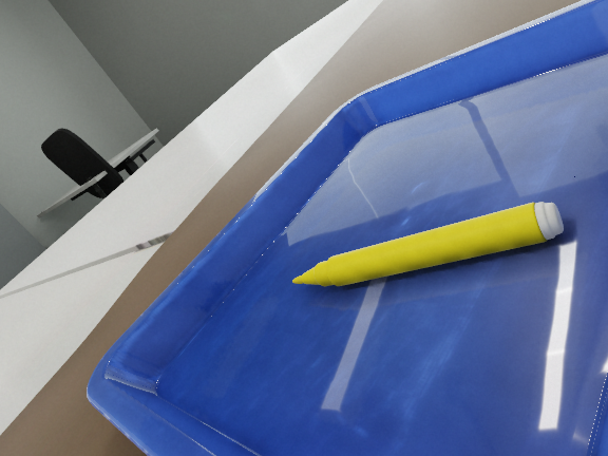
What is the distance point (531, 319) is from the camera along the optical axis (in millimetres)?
155

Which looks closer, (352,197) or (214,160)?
(352,197)

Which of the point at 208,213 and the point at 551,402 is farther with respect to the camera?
the point at 208,213

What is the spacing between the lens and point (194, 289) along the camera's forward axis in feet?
0.947

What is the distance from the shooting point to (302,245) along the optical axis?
0.293 m

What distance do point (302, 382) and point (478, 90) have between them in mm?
249

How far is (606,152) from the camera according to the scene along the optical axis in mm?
202

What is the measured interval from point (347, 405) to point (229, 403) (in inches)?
2.58

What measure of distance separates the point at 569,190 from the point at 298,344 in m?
0.135

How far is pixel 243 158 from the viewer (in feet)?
2.004

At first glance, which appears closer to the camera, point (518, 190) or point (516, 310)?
point (516, 310)

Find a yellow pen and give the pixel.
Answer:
(459,245)

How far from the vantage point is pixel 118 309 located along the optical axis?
421 mm

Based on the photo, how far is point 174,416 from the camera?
0.645ft

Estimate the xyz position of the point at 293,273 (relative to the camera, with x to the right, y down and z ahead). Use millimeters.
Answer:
(-7, 28, 269)

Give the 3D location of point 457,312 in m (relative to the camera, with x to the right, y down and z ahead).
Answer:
(0.058, 0.032, 0.175)

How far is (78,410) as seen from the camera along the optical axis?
30.1 centimetres

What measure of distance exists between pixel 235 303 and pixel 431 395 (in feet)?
0.507
